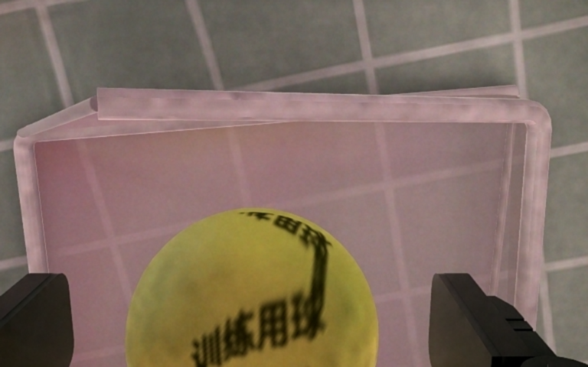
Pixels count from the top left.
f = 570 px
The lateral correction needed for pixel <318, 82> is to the right.
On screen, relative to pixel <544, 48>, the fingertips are lower.
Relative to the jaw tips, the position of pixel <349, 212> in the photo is higher.
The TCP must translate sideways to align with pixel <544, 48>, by 8.6 cm to the right.
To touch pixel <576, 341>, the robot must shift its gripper 10.7 cm to the right, 4.1 cm down and 5.8 cm forward.
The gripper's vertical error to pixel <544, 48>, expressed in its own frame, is 5.7 cm up.
